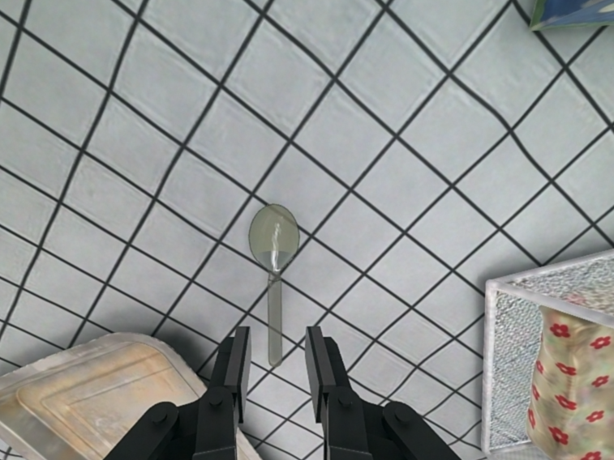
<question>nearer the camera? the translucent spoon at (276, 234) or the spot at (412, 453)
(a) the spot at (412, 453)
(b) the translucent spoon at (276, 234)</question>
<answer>(a) the spot at (412, 453)</answer>
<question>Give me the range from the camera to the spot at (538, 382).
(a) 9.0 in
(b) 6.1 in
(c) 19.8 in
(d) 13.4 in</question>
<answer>(a) 9.0 in</answer>
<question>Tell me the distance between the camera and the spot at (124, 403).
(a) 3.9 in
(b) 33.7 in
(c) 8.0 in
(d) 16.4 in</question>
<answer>(c) 8.0 in</answer>
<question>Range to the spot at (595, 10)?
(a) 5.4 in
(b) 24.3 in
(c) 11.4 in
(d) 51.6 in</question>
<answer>(a) 5.4 in</answer>
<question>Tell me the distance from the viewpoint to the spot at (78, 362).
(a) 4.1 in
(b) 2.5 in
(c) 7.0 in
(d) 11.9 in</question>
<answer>(c) 7.0 in</answer>
